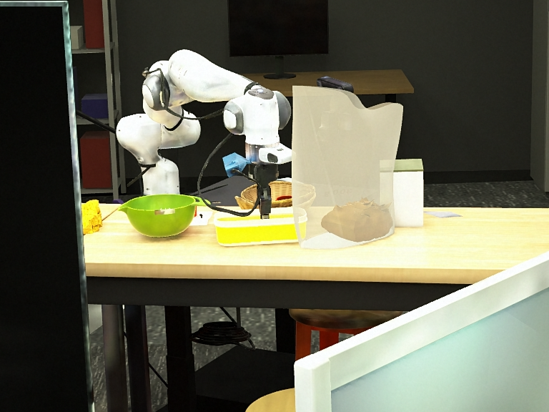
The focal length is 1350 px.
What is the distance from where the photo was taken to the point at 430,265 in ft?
10.65

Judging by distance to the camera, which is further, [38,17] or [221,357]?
[221,357]

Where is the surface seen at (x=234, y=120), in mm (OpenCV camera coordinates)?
(-102, -219, 3467)

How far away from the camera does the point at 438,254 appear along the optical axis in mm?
3341

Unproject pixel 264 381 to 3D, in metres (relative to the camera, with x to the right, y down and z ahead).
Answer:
(-0.036, 0.611, 4.709)

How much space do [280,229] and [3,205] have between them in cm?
112.8

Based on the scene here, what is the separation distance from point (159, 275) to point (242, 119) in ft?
1.48

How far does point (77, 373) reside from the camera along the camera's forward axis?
8.312 ft

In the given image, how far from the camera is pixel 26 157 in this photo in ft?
8.02

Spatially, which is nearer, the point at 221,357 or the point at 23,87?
the point at 23,87

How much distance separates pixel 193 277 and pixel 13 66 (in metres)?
1.07

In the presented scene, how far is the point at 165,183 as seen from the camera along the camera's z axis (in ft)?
13.56

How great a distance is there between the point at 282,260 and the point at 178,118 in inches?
34.07

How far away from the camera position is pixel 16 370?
2.56 m

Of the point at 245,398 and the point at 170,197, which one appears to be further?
the point at 245,398

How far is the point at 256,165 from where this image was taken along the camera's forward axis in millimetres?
3454

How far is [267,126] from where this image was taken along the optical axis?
3.42 meters
